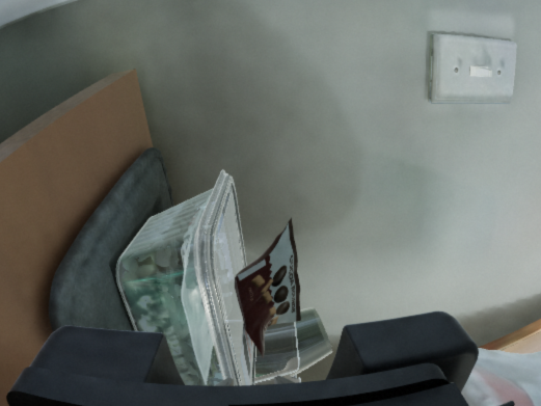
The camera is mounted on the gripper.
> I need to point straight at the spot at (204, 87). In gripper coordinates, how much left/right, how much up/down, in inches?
It's 1.7 in to the left and 5.0 in up in the gripper's frame.
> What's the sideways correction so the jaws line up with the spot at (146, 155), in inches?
About 3.3 in to the left, I think.
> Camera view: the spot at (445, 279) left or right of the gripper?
The spot at (445, 279)? right.
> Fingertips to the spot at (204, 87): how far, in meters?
Something like 0.262 m.
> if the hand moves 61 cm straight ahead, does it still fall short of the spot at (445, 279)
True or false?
false
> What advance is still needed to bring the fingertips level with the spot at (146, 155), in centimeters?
Roughly 16.4 cm.
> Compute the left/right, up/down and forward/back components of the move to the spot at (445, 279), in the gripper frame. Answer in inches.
The fingertips will meet the spot at (445, 279) after a gripper-frame move of 12.0 in to the right, 5.4 in down and 10.8 in forward.
